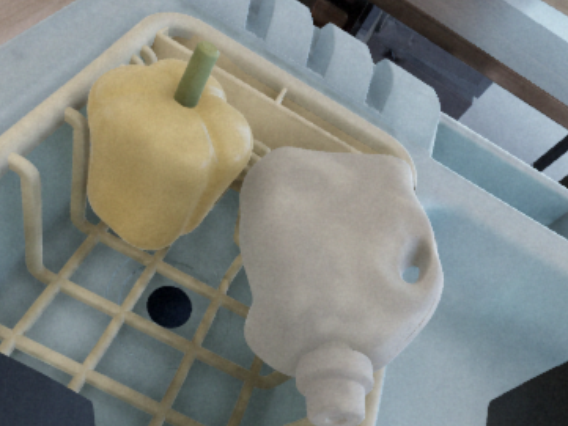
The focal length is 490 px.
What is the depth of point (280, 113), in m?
0.201
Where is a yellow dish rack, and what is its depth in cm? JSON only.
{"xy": [290, 121], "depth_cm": 20.2}
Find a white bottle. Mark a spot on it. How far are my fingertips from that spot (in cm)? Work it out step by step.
Where the fingertips would meet: pixel (290, 425), depth ≈ 9.4 cm
White bottle: pixel (295, 247), depth ≈ 13.6 cm
Forward = object depth − fingertip depth = 13.6 − 9.4 = 4.2 cm
Right of the fingertips ≈ 0.2 cm
Down from the fingertips ≈ -3.3 cm
Distance = √(forward² + right² + down²) = √(4.2² + 0.2² + (-3.3)²) = 5.3 cm
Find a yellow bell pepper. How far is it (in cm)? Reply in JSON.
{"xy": [172, 157], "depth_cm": 14.2}
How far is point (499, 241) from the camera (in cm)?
23.1
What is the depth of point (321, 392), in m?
0.117
